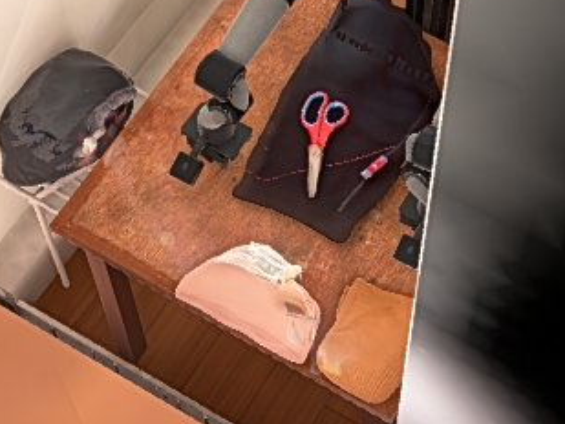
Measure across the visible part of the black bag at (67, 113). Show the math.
Actual size: about 28.2 cm
Opposite edges: (10, 182), (110, 62)
Apparent size = sqrt((110 - 10)^2 + (182 - 62)^2) = 156 px
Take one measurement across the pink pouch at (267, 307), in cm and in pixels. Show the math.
Actual size: about 21.9 cm
Opposite edges: (197, 267), (315, 334)
Apparent size = sqrt((315 - 197)^2 + (334 - 267)^2) = 136 px
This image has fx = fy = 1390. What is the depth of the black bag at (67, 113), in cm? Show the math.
Depth = focal length * actual size / apparent size = 1390 * 28.2 / 156 = 251.3 cm
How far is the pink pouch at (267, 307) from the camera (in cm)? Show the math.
Depth = focal length * actual size / apparent size = 1390 * 21.9 / 136 = 223.8 cm
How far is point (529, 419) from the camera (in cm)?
181.9
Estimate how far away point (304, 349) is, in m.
2.127
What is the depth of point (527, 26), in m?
1.157
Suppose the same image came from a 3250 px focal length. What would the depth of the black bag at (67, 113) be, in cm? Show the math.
Depth = focal length * actual size / apparent size = 3250 * 28.2 / 156 = 587.5 cm
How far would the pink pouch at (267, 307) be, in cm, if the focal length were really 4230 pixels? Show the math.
Depth = focal length * actual size / apparent size = 4230 * 21.9 / 136 = 681.2 cm
